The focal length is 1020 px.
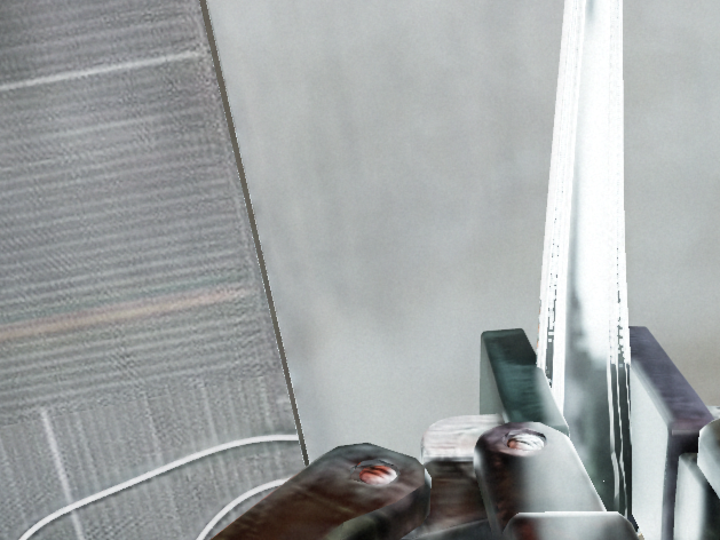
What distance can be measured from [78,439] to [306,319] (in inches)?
35.53

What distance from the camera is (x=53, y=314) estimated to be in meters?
1.063

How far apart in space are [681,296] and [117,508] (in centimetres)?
97.1

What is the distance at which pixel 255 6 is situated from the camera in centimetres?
24.8

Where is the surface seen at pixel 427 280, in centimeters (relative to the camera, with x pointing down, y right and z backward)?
(0.3, 1.8, -27.4)

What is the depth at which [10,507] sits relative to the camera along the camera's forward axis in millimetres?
1137

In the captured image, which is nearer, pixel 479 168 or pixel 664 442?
pixel 664 442

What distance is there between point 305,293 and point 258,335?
816 mm

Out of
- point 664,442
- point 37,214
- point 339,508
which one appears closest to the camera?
point 339,508

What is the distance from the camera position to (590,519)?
0.325 feet

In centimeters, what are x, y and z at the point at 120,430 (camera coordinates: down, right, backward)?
(17.4, -25.9, -111.2)

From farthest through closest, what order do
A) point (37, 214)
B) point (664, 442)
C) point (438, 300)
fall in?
1. point (37, 214)
2. point (438, 300)
3. point (664, 442)

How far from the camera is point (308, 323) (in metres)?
0.276

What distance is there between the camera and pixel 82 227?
1033mm

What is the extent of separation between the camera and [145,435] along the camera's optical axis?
1115 millimetres

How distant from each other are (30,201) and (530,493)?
979mm

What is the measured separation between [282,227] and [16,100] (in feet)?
2.624

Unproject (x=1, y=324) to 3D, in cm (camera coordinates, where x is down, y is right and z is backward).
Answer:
(5.6, -37.2, -106.4)

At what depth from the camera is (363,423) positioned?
11.30 inches

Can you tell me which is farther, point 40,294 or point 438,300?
point 40,294

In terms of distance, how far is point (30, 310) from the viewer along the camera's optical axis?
1.061m

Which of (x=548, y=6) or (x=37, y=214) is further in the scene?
(x=37, y=214)

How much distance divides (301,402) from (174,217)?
0.775 meters
